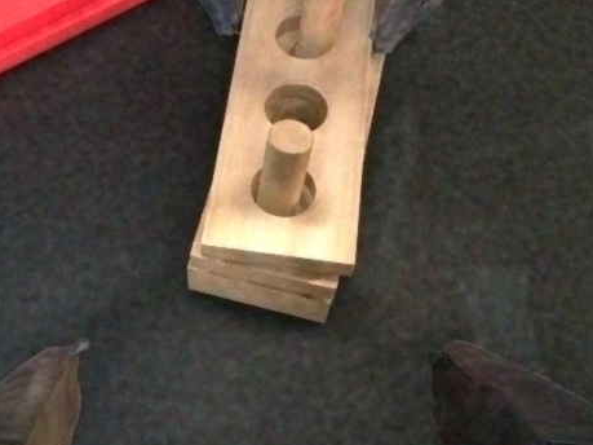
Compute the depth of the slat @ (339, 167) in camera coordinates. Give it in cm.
The camera is 16.1 centimeters from the slat @ (339, 167).
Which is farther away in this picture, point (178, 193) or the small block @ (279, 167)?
The more distant is point (178, 193).
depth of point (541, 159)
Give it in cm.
19.4 centimeters or so.
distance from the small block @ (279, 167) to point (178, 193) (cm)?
That's roughly 4.2 centimeters.
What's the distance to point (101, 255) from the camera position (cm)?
Close to 17.0 centimeters.
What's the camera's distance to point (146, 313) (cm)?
16.5 centimeters or so.
